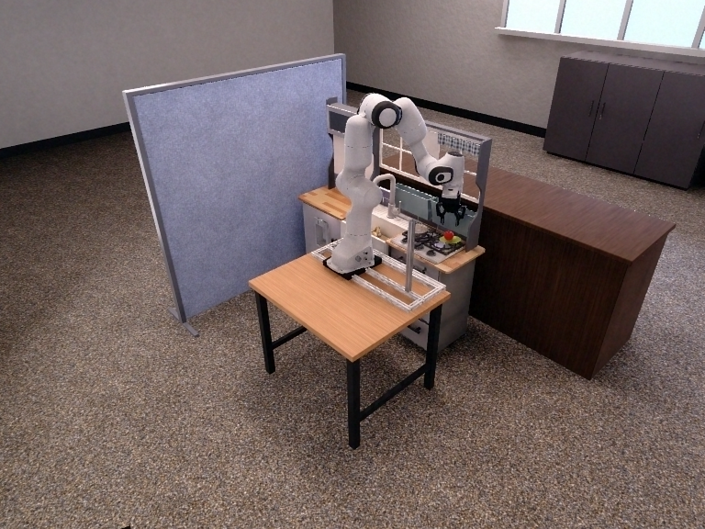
What depth would a depth sensor at the camera report for the spot at x=664, y=253? Measure in feet. A rough figure will do. 11
Of the spot at x=419, y=290 and the spot at x=298, y=365, which has the smaller depth? spot at x=419, y=290
I'd like to know the distance between the spot at x=382, y=502 and the spot at x=105, y=482. Measure in feet. A rough figure will do. 4
